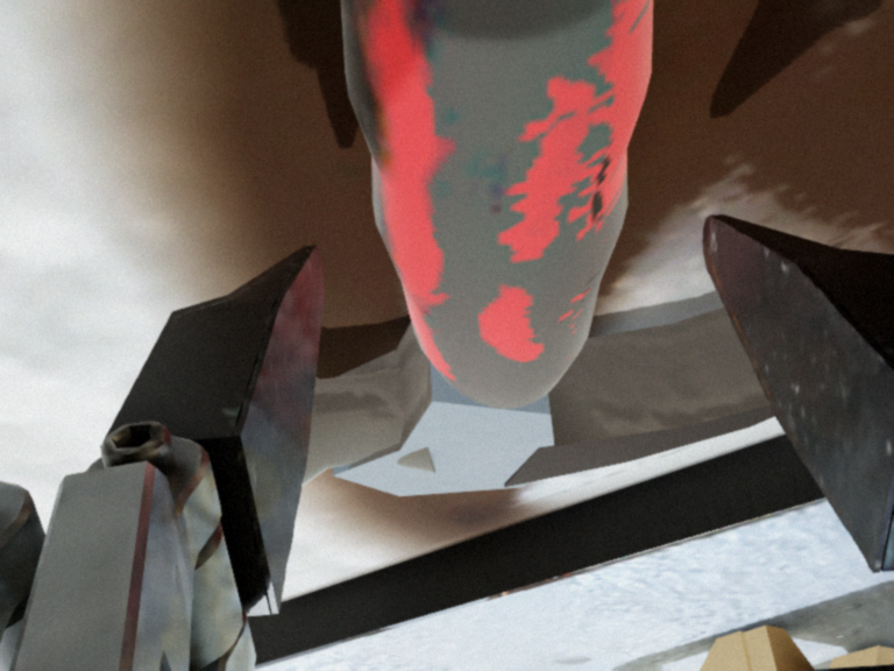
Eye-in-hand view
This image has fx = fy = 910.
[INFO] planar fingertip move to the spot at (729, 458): 7 centimeters right and 9 centimeters down.
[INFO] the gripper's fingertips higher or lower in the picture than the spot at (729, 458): Higher.
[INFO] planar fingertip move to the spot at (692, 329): 4 centimeters right and 3 centimeters down.
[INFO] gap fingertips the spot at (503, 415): 4 centimeters.
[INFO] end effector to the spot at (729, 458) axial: 7 centimeters.
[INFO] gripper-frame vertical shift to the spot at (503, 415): 4 centimeters down.
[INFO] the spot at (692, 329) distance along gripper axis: 4 centimeters.
